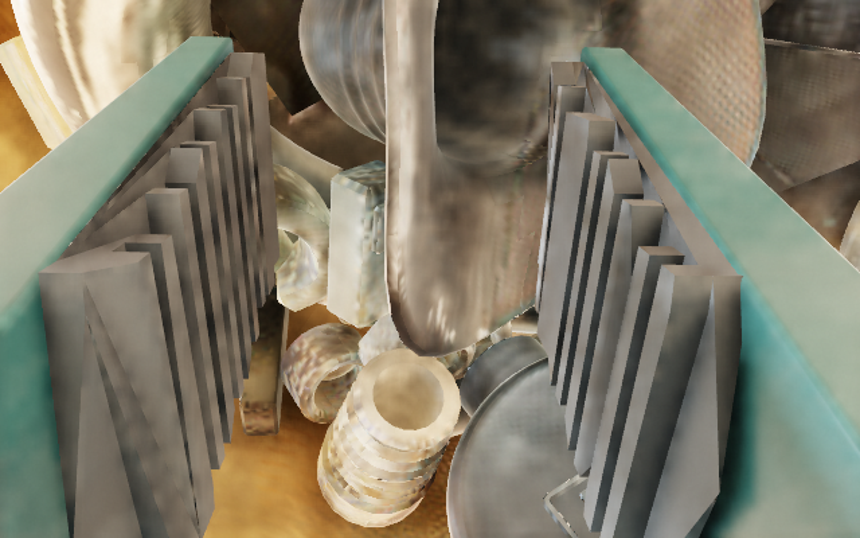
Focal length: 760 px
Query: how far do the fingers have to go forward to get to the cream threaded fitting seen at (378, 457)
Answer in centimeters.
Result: 1.7
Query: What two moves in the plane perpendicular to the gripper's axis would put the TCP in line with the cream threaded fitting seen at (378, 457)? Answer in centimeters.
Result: 0.6 left, then 6.0 down
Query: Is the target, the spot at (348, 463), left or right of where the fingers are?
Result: left
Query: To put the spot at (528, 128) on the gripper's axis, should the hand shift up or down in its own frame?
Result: down
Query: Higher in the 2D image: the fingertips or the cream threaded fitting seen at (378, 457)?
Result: the fingertips
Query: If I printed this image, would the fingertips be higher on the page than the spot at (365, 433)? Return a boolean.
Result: true
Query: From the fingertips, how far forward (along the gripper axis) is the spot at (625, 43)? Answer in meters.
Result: 0.051
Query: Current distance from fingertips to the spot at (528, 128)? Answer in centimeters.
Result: 5.7
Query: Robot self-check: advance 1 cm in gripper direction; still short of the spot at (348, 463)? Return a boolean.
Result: true
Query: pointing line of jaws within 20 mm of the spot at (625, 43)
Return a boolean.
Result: false
